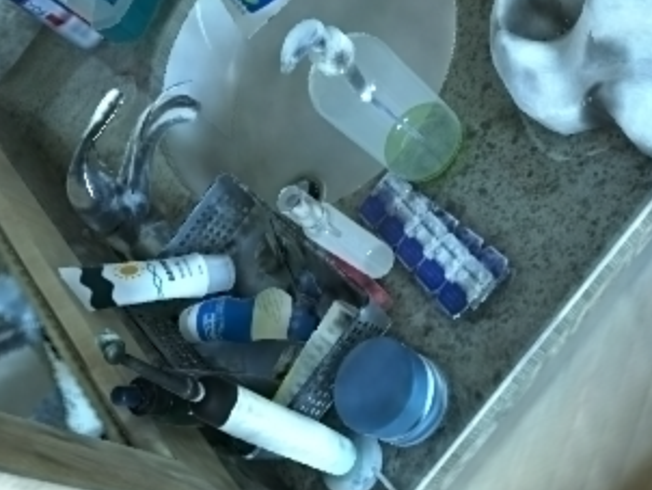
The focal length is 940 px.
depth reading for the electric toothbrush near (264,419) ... 62 centimetres
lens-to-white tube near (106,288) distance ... 80 centimetres
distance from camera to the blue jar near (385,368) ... 67 centimetres
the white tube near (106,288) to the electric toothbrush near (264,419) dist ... 24 centimetres
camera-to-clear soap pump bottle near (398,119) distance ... 71 centimetres
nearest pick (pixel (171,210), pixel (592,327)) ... pixel (592,327)
